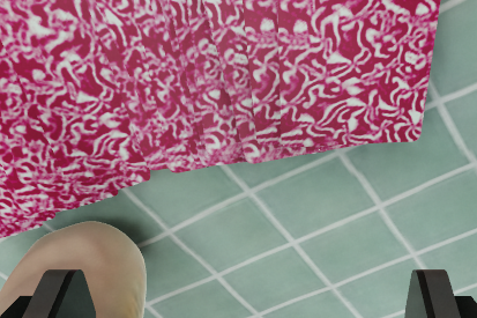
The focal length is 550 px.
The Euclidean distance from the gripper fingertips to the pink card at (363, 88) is 102mm.
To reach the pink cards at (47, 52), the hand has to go left.
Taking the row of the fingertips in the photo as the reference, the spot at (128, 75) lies above it.
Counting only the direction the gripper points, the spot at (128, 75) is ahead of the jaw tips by 104mm.
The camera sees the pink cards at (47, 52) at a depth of 212mm.
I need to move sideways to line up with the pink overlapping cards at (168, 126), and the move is 42mm left.
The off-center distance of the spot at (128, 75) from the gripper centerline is 55mm left.
